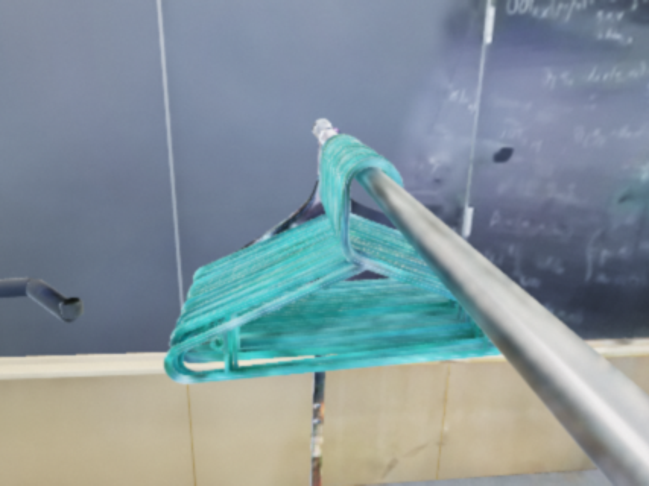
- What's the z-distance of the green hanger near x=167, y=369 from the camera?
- About 51.3 cm.
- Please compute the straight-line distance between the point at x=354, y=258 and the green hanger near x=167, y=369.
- About 22.1 cm.
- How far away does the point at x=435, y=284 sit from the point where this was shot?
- About 54.3 cm.
